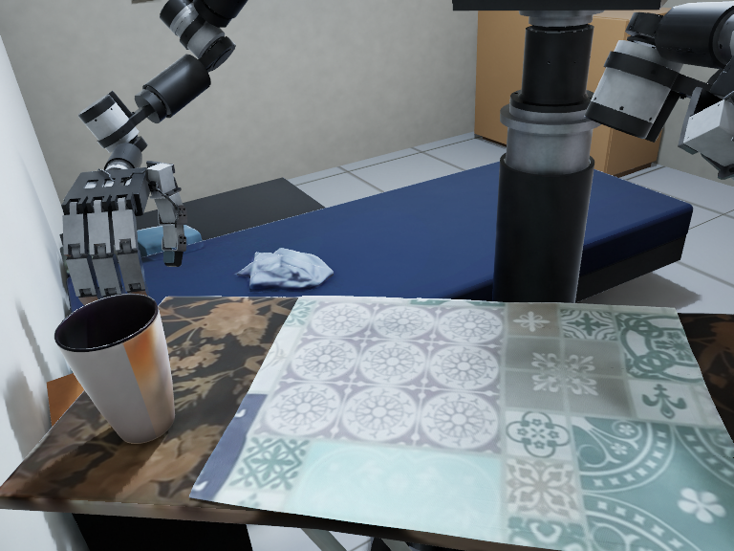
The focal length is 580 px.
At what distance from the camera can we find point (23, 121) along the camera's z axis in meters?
2.387

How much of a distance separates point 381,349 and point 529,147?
46.5 centimetres

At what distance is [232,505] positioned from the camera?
1.640ft

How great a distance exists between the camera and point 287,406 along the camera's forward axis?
60.0 centimetres

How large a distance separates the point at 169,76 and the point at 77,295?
480 mm

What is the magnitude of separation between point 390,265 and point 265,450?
1.215 metres

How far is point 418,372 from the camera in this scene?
0.629 metres

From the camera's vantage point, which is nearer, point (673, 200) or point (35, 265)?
point (35, 265)

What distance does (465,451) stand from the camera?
20.88 inches

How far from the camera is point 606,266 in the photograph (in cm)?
187.5

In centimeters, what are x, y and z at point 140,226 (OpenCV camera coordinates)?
(-89.0, -19.3, 227.9)

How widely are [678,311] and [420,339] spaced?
6.069ft

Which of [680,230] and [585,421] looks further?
[680,230]

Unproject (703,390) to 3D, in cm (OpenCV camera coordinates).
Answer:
(33.6, 11.5, 58.0)

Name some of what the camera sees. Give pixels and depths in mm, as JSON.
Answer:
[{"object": "white cup", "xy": [122, 383], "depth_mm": 520}, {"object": "crumpled cloth", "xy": [302, 270], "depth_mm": 1661}]

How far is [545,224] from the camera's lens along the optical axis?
3.209 ft

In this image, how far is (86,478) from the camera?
21.33 inches

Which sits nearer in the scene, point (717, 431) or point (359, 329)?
point (717, 431)
